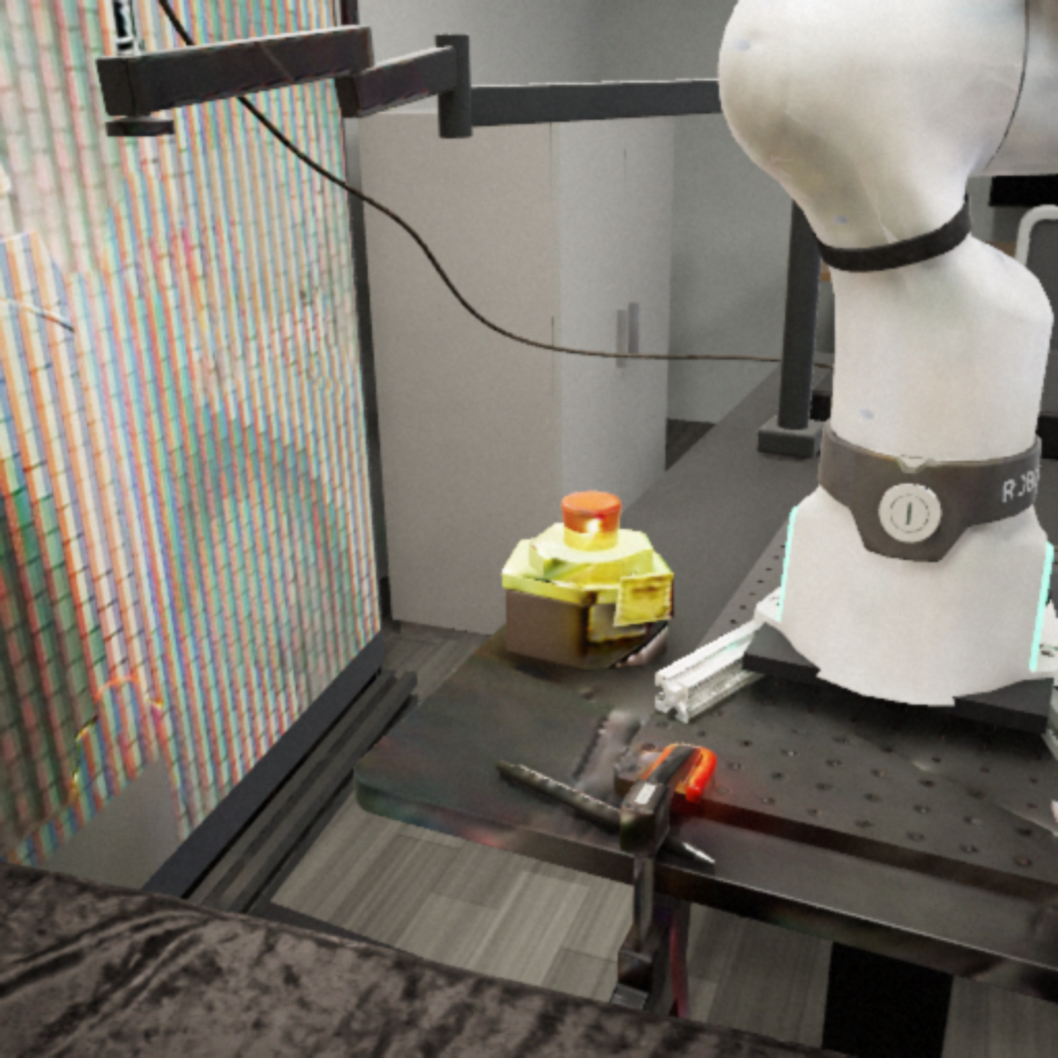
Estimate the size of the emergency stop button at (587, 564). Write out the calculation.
Physical span ≈ 12.2 cm
Edge pixels: (587, 491), (587, 671)
Span in the image = 671 - 491 = 180 px
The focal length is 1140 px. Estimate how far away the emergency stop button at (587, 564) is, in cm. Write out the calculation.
Depth = focal length · physical span / span in the image = 1140 · 12.2 / 180 = 77.3 cm
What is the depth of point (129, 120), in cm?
56.3
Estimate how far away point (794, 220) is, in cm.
112.1
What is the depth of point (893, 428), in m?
0.604
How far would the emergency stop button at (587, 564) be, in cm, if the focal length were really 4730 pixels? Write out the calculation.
Depth = focal length · physical span / span in the image = 4730 · 12.2 / 180 = 320.6 cm
